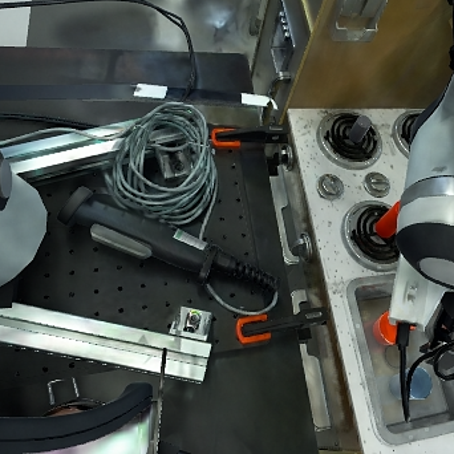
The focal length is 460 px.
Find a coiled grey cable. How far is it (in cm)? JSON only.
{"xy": [162, 118], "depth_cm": 56.7}
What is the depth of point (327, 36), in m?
0.744
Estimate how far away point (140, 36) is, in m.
1.603
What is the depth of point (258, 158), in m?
0.658
